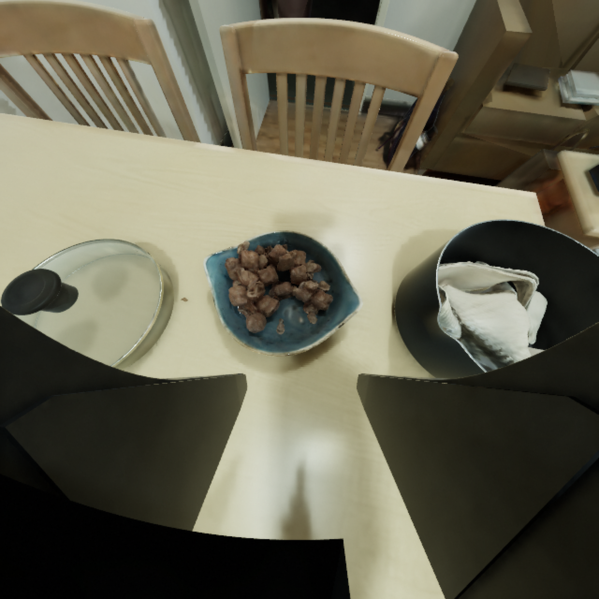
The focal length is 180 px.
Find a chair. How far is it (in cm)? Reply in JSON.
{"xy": [317, 45], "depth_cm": 36.0}
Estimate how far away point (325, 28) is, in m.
0.343
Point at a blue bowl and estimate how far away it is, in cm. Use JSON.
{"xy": [304, 334], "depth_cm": 24.4}
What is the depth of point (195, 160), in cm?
36.7
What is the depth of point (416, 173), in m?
1.426
